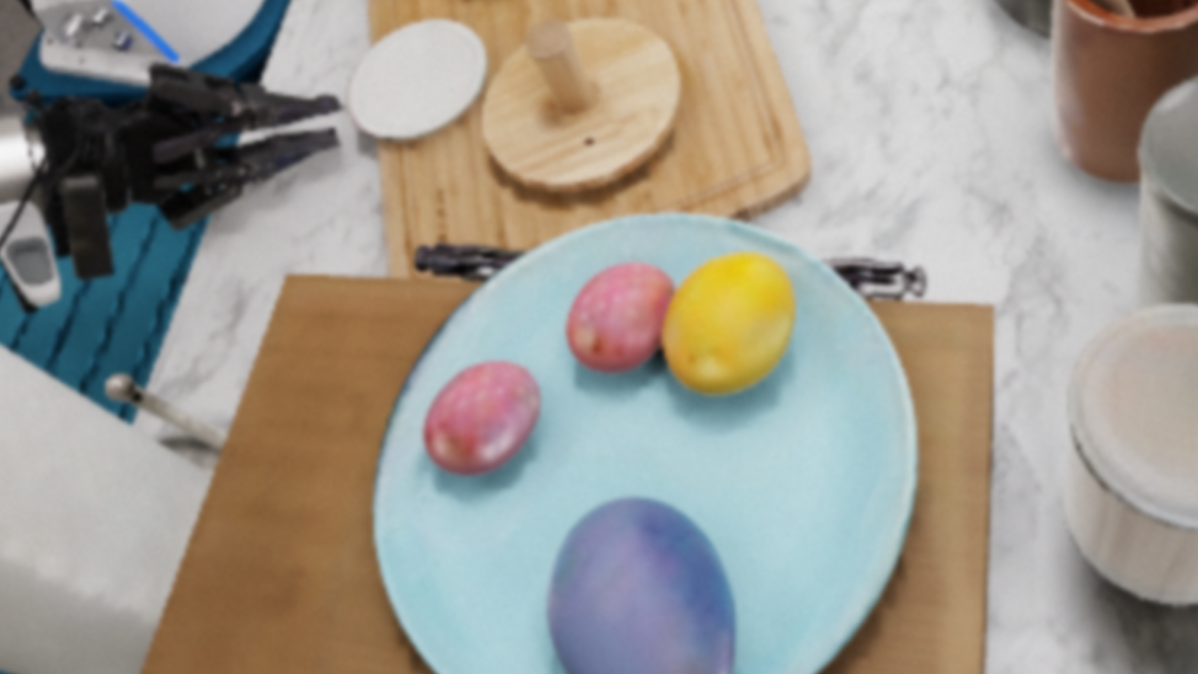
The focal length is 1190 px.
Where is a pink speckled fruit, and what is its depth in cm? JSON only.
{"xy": [480, 407], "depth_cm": 56.1}
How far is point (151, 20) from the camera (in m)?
0.976
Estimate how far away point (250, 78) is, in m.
1.054
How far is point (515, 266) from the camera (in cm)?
62.8
